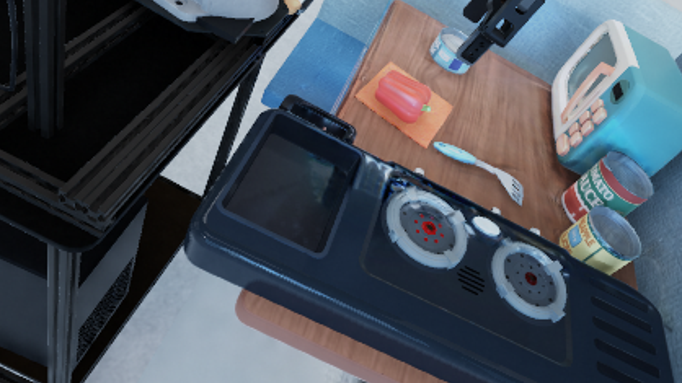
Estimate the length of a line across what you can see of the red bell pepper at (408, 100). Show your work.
Actual size ≈ 6.7 cm
Edges: (378, 85), (429, 110)
Size in the image = sqrt((429 - 378)^2 + (110 - 85)^2) = 57 px
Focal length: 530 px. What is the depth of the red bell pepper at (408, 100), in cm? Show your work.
Depth = focal length * actual size / size in the image = 530 * 6.7 / 57 = 62.3 cm
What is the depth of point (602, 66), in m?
0.700
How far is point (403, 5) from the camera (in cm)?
84.4
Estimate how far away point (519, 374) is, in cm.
43.7
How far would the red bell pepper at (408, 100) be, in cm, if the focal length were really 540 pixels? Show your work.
Depth = focal length * actual size / size in the image = 540 * 6.7 / 57 = 63.5 cm
